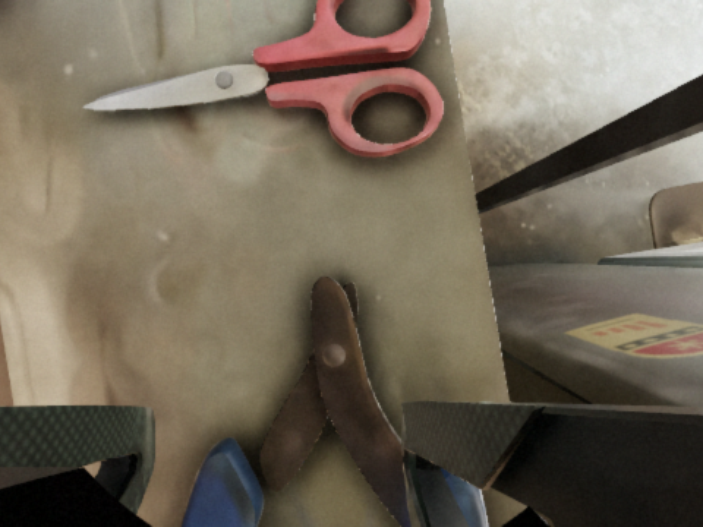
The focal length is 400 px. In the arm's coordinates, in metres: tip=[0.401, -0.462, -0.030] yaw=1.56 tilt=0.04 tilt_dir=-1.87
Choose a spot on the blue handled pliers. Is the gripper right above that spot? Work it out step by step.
Blue handled pliers: pixel (350, 398)
Going straight down, the gripper lands at: (303, 377)
Error right in the image ≈ 0.016 m
Error up in the image ≈ -0.006 m
Image right, in the arm's axes = (cos(yaw), sin(yaw)) = (cos(1.56), sin(1.56)) = (0.011, 1.000)
Image up, in the arm's axes = (-sin(yaw), cos(yaw)) = (-1.000, 0.011)
Move = error right × image right + error up × image up = 0.016 × (0.011, 1.000) + (-0.006) × (-1.000, 0.011) = (0.006, 0.016) m
Goal = tip + move = (0.401, -0.462) + (0.006, 0.016) = (0.407, -0.446) m
Length of the move = √(0.006² + 0.016²) = 0.017 m
Lined up (within 0.02 m)? 0.017 < 0.02, so yes
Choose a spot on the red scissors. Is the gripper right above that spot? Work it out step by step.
Red scissors: pixel (185, 90)
Going straight down, the gripper lands at: (303, 377)
Error right in the image ≈ -0.043 m
Error up in the image ≈ 0.103 m
Image right, in the arm's axes = (cos(yaw), sin(yaw)) = (cos(1.56), sin(1.56)) = (0.011, 1.000)
Image up, in the arm's axes = (-sin(yaw), cos(yaw)) = (-1.000, 0.011)
Move = error right × image right + error up × image up = -0.043 × (0.011, 1.000) + 0.103 × (-1.000, 0.011) = (-0.103, -0.042) m
Goal = tip + move = (0.401, -0.462) + (-0.103, -0.042) = (0.298, -0.504) m
Length of the move = √((-0.103)² + (-0.042)²) = 0.111 m
Lined up (within 0.02 m)? 0.111 ≥ 0.02, so no
